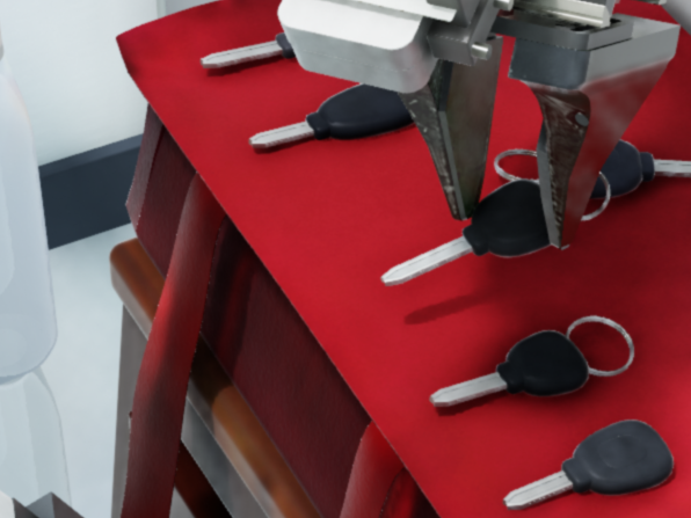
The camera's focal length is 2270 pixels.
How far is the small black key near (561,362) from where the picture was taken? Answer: Estimated at 76.1 cm.
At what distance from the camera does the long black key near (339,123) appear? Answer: I'd say 85.1 cm.
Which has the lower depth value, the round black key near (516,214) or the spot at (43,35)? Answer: Looks like the round black key near (516,214).
